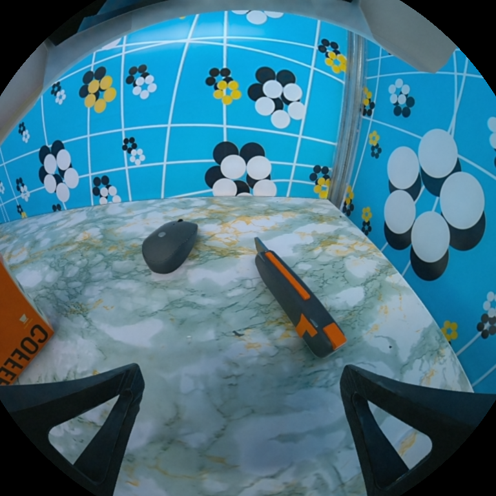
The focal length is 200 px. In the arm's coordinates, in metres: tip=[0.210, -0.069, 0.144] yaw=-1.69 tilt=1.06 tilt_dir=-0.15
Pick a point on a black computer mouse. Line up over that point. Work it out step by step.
Black computer mouse: pixel (179, 237)
Going straight down, the gripper lands at: (239, 406)
Gap right in the image ≈ -0.071 m
Gap up in the image ≈ 0.156 m
Image right, in the arm's axes = (cos(yaw), sin(yaw)) = (cos(-1.69), sin(-1.69)) = (-0.119, -0.993)
Image up, in the arm's axes = (-sin(yaw), cos(yaw)) = (0.993, -0.119)
Move = gap right × image right + gap up × image up = -0.071 × (-0.119, -0.993) + 0.156 × (0.993, -0.119) = (0.163, 0.052) m
New position = tip + move = (0.210, -0.069) + (0.163, 0.052) = (0.373, -0.017) m
Length of the move = √(0.163² + 0.052²) = 0.171 m
Lined up already (within 0.02 m)? 0.171 ≥ 0.02, so no
